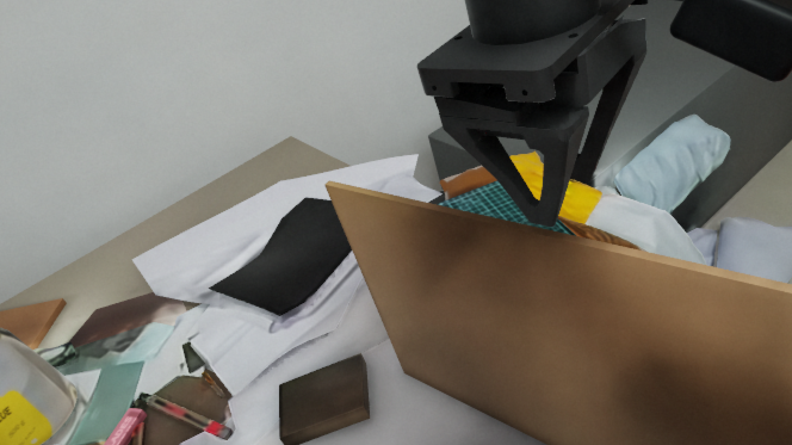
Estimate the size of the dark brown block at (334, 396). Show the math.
True span ≈ 9.5 cm
Edges: (279, 417), (367, 384)
Span in pixels = √((367 - 279)² + (417 - 384)²) = 94 px
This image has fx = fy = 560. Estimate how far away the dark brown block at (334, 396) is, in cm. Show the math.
Distance = focal length × true span / span in pixels = 560 × 9.5 / 94 = 56.6 cm
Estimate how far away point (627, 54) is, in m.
0.254
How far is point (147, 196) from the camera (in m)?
1.255
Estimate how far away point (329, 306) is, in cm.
66.5
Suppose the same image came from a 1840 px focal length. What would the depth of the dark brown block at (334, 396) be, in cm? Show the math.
Distance = focal length × true span / span in pixels = 1840 × 9.5 / 94 = 186.0 cm
